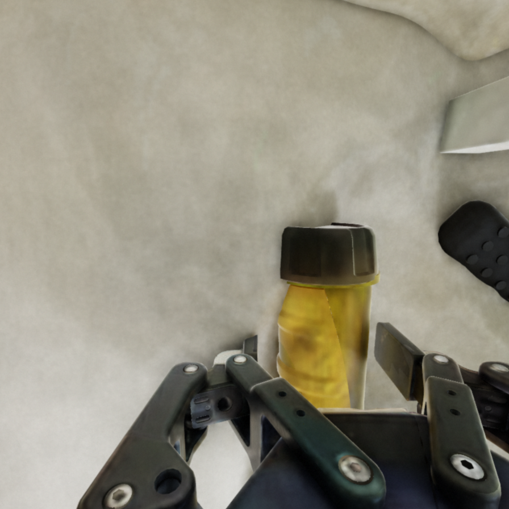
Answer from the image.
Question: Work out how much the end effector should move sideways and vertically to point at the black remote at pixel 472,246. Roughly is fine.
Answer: 0.11 m to the right; 0.05 m up.

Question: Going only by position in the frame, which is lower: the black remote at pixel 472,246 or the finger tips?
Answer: The finger tips.

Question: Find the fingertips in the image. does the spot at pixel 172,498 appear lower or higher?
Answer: Lower.

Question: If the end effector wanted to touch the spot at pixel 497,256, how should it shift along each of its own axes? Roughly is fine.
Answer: 0.13 m to the right; 0.04 m up; 0.04 m forward.

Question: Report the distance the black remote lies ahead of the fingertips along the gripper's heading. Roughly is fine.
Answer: Roughly 0.03 m.

